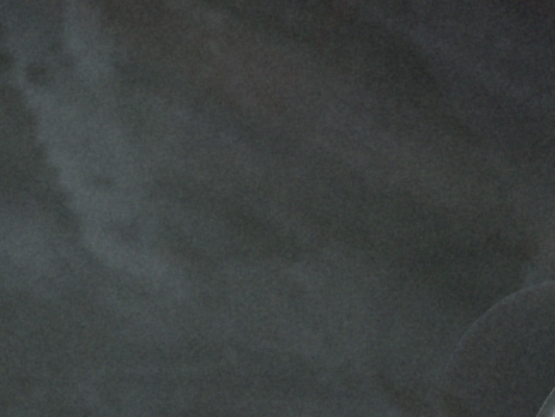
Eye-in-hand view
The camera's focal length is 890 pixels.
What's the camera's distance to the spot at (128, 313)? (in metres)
Around 0.265 metres.
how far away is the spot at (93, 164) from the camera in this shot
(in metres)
The spot at (93, 164) sits about 0.263 metres away.
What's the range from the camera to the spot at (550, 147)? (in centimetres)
26.8 centimetres from the camera.
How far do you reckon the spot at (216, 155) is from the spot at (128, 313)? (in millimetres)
Best guess: 53 millimetres.
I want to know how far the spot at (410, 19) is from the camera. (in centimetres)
Estimated at 26.4 centimetres.
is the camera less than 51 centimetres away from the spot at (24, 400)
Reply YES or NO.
YES
